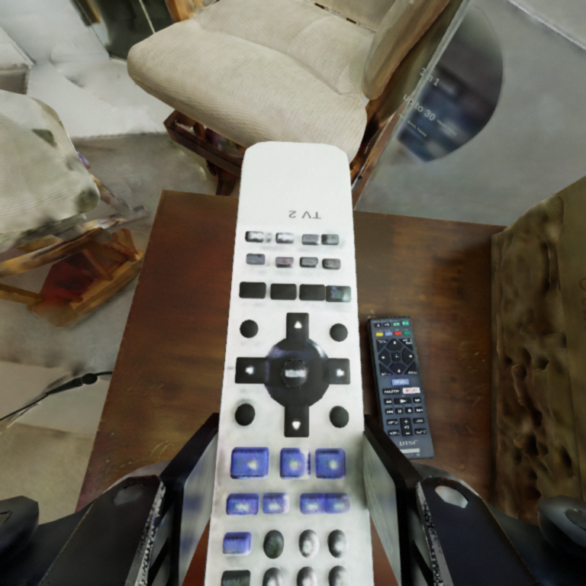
[request] depth of pixel (x=570, y=452)
Use m.
[reply] around 0.160 metres
[request] Depth estimate for the black remote located at (x=392, y=346), please. Use m.
[reply] around 0.219 metres
[request] i need the depth for pixel (x=98, y=239)
Use m.
[reply] around 0.584 metres
[request] Figure out whether pixel (x=116, y=167) or pixel (x=333, y=302) is nearer the camera.
[reply] pixel (x=333, y=302)
